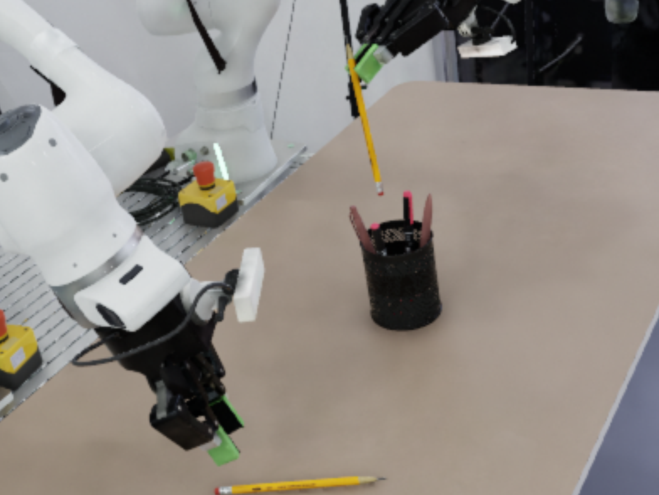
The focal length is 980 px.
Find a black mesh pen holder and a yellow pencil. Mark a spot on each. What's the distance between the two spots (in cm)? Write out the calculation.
Black mesh pen holder: pixel (417, 319), depth ~ 110.6 cm
Yellow pencil: pixel (367, 480), depth ~ 90.2 cm
Gap across the image ~ 14.1 cm
Depth gap = 110.6 - 90.2 = 20.4 cm
Straight-line distance = sqrt(gap across the image**2 + depth gap**2) = sqrt(14.1**2 + 20.4**2) = 24.8 cm
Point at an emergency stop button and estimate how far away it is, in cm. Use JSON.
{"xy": [21, 361], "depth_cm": 137.4}
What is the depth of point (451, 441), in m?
0.936
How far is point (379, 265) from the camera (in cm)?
108.4
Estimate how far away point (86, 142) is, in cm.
85.0
